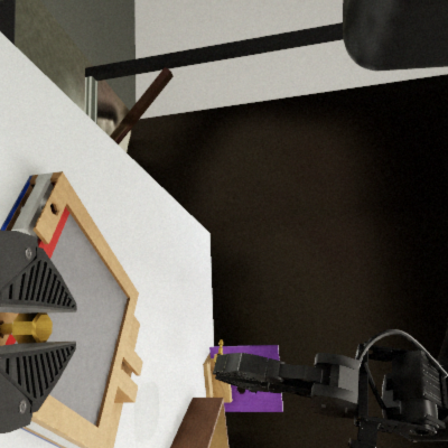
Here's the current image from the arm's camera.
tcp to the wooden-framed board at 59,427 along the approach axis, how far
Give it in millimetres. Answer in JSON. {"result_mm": 54}
